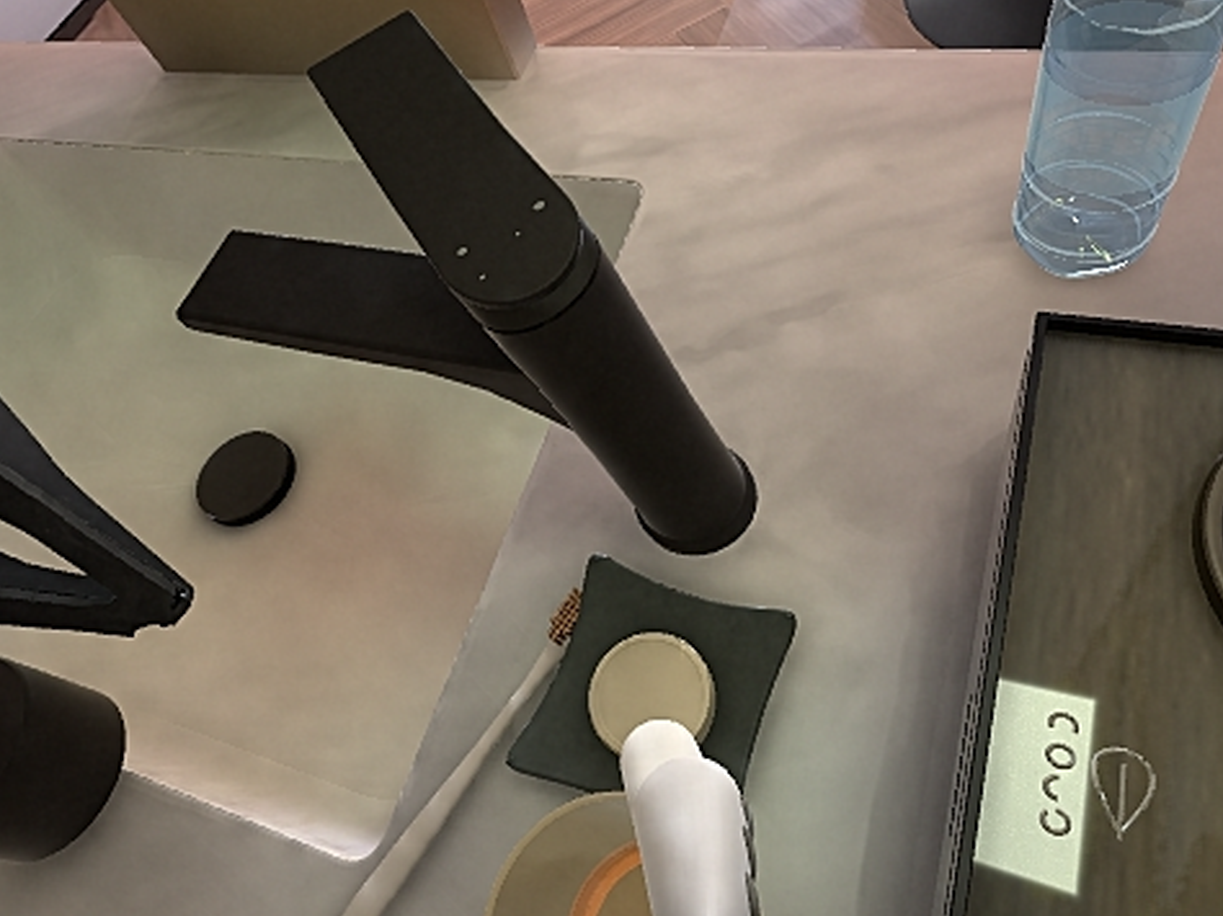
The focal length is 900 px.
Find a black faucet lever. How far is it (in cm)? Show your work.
Pixel: (393, 122)
Opposite edges: (397, 215), (512, 135)
Size in pixels = √((512 - 397)² + (215 - 135)²) = 140 px
Actual size ≈ 4.3 cm
Depth = focal length · actual size / size in pixels = 900 · 4.3 / 140 = 27.6 cm
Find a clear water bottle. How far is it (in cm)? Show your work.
Pixel: (1159, 32)
Opposite edges: (1039, 67), (1197, 120)
Size in pixels = √((1197 - 1039)² + (120 - 67)²) = 167 px
Actual size ≈ 5.7 cm
Depth = focal length · actual size / size in pixels = 900 · 5.7 / 167 = 30.7 cm
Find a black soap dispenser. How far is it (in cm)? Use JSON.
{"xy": [65, 765], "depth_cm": 34.4}
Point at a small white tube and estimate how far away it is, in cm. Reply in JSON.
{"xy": [718, 842], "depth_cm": 7.2}
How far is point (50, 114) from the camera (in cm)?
67.3
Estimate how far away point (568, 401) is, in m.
0.288
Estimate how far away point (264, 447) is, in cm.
60.5
